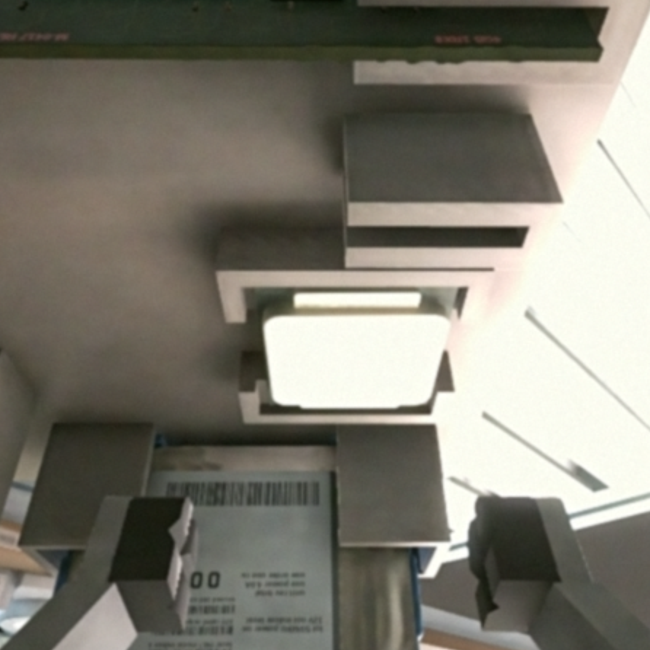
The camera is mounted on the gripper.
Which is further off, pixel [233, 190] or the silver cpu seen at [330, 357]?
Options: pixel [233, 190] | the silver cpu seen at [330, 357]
the silver cpu seen at [330, 357]
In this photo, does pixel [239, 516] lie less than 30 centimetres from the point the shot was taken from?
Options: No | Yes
Yes
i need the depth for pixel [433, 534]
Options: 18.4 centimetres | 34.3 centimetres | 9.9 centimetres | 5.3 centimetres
18.4 centimetres
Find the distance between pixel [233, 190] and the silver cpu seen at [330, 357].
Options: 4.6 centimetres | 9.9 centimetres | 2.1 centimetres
4.6 centimetres
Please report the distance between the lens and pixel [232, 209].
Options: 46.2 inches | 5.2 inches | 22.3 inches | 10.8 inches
5.2 inches
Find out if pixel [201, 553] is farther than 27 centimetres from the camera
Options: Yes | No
No
